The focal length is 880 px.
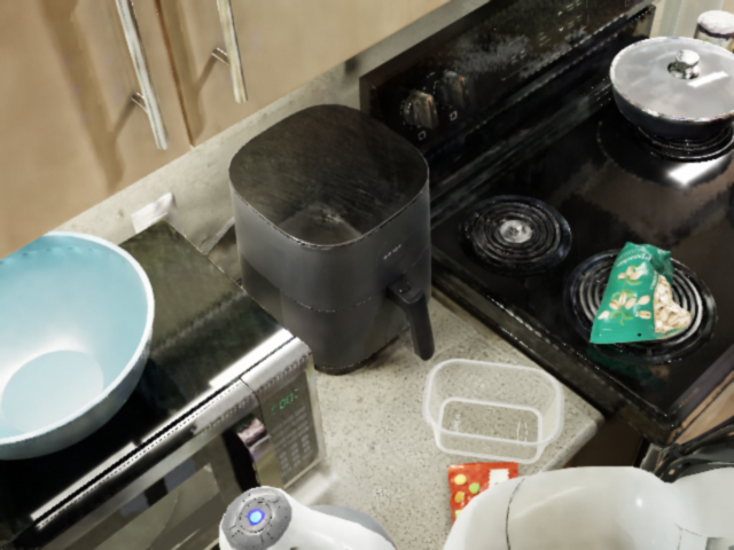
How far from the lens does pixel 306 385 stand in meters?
1.101

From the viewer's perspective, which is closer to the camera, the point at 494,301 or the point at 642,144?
the point at 494,301

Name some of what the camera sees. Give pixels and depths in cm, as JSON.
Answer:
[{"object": "clear plastic container", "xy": [463, 416], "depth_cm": 132.7}, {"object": "green sachet", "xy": [640, 299], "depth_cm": 132.7}, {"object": "black air fryer", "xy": [315, 275], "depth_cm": 122.2}, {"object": "frying pan", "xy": [692, 128], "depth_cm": 158.2}]

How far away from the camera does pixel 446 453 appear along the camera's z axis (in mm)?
1289

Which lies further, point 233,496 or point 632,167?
point 632,167

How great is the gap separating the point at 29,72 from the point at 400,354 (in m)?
0.835

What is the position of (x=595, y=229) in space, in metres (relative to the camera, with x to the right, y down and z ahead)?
(0.392, -0.078, 1.506)

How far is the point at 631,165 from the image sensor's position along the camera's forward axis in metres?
1.609

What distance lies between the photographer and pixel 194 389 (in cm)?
104.3

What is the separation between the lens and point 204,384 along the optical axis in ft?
3.436

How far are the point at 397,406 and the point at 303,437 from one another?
21.9 cm

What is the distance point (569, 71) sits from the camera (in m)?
1.671

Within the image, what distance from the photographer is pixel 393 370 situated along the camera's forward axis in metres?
1.389

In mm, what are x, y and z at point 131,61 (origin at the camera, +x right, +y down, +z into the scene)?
(-202, -183, 754)

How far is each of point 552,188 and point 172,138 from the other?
906 millimetres

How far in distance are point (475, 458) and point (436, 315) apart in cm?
27.1

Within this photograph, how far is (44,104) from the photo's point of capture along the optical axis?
71.8 cm

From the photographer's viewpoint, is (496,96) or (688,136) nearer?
(496,96)
